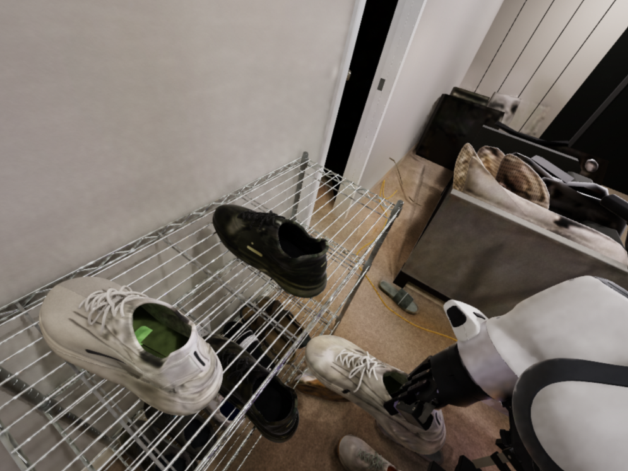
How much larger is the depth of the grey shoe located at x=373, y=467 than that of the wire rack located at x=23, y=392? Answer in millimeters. approx. 627 millimetres
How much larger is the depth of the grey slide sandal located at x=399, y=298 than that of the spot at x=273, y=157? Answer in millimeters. approx. 780 millimetres
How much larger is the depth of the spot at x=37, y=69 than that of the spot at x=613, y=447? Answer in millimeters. approx. 166 millimetres
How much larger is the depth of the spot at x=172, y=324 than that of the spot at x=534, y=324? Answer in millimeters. approx. 106 millimetres
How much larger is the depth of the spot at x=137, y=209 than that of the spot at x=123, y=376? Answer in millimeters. approx. 190 millimetres
